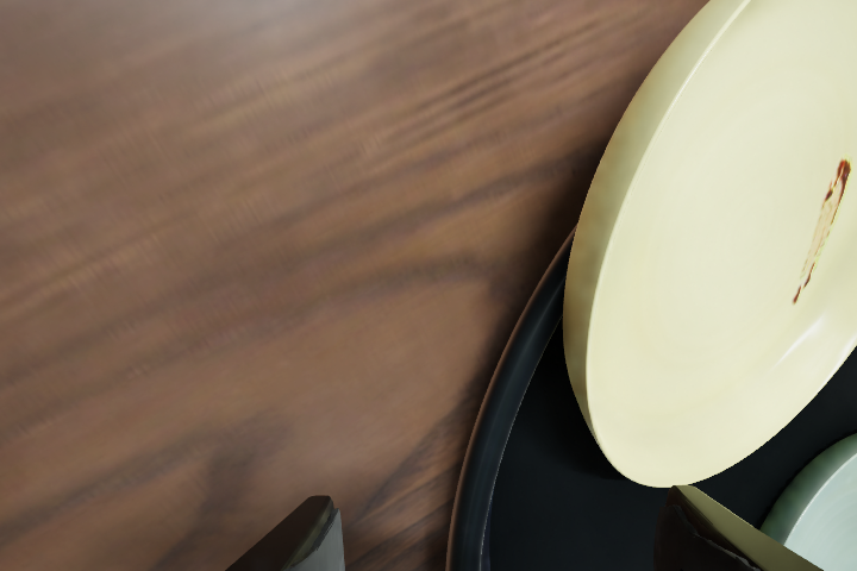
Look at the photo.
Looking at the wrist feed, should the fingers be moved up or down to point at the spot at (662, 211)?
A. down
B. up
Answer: B. up
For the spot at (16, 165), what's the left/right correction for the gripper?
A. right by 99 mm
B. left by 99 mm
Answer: B. left by 99 mm
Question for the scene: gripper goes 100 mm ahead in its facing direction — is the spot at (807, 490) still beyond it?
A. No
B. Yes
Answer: B. Yes
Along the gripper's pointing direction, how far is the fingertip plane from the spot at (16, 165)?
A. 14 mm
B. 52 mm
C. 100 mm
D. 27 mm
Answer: B. 52 mm
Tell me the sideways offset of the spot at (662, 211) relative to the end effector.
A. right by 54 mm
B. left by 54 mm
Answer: A. right by 54 mm
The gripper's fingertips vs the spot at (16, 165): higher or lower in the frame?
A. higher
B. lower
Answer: B. lower
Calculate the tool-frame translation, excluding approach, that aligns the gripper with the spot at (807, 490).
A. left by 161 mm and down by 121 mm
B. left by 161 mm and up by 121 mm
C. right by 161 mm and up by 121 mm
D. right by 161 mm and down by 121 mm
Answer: D. right by 161 mm and down by 121 mm
